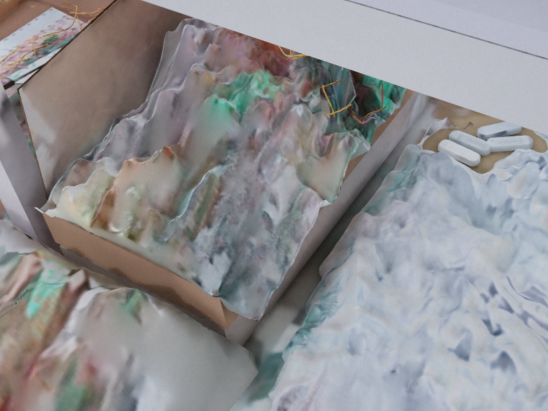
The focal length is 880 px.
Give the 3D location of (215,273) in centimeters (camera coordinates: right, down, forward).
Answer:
(-5.9, 6.7, 87.6)

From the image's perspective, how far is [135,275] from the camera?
3.132ft

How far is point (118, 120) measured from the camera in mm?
1031

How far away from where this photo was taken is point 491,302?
0.920 m

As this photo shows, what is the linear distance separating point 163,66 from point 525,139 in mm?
462

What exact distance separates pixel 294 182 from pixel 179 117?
0.479ft

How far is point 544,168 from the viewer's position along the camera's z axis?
3.424ft

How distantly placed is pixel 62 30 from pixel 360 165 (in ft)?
1.806

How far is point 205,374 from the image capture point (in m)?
0.892

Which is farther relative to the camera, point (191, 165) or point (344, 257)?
point (344, 257)

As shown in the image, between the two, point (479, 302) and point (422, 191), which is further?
point (422, 191)

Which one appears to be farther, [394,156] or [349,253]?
[394,156]

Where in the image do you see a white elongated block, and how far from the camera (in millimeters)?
(496,146), 1115 millimeters

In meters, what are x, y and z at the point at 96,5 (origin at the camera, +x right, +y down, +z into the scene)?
(-0.290, -0.325, 1.433)

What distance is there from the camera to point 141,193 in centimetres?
90.6

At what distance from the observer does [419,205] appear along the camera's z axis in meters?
0.993

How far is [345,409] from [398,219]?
23.7 centimetres

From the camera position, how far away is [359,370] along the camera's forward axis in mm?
872
